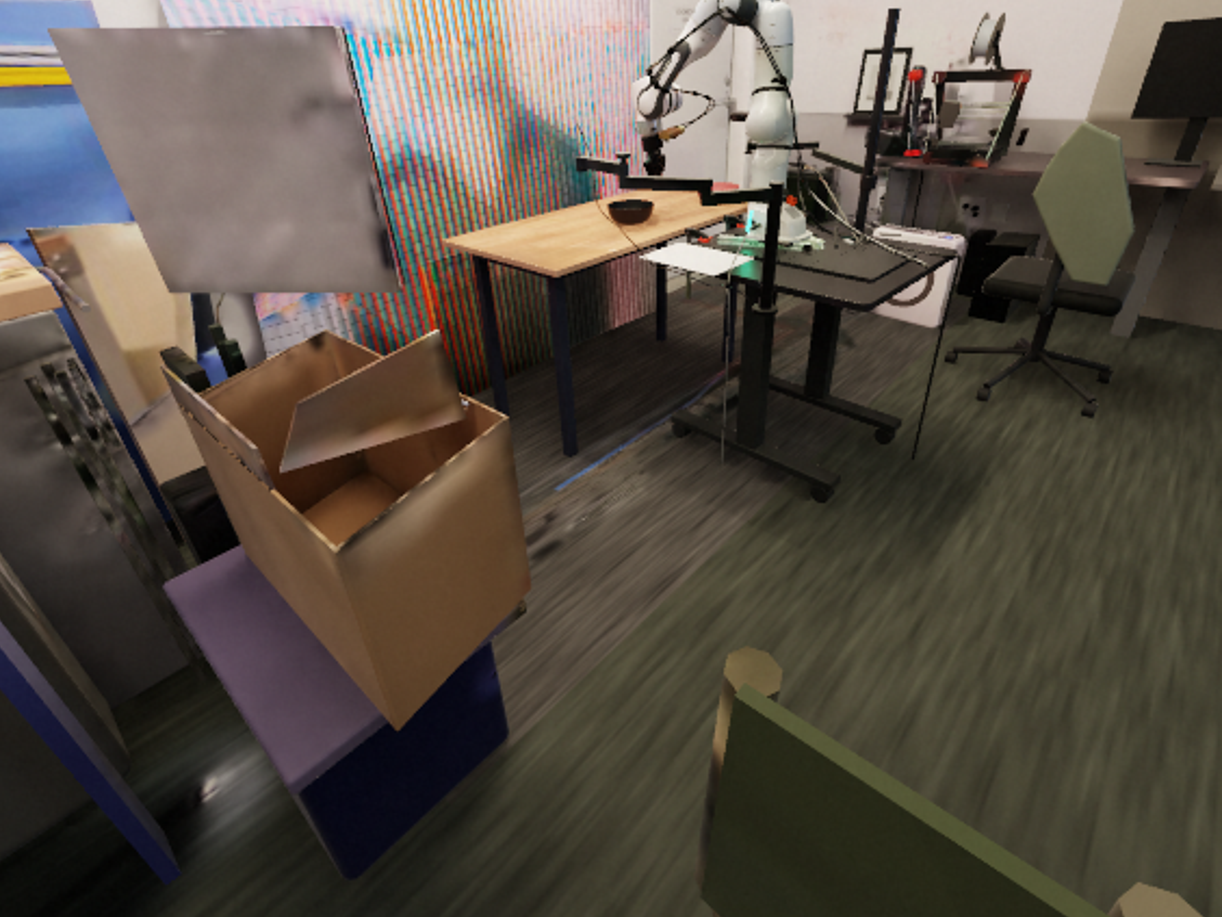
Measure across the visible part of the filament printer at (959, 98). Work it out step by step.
Physical span ≈ 49.9 cm
Endpoints: (910, 83), (1015, 116)
Span in the image = √((1015 − 910)² + (116 − 83)²) = 110 px
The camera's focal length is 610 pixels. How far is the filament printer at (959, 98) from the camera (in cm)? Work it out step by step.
Distance from the camera = focal length × physical span ÷ span in the image = 610 × 49.9 ÷ 110 = 276.7 cm
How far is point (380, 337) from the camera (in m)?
2.298
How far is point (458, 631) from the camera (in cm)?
88.1
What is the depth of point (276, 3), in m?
1.783
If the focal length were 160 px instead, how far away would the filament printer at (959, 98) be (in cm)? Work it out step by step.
Distance from the camera = focal length × physical span ÷ span in the image = 160 × 49.9 ÷ 110 = 72.6 cm
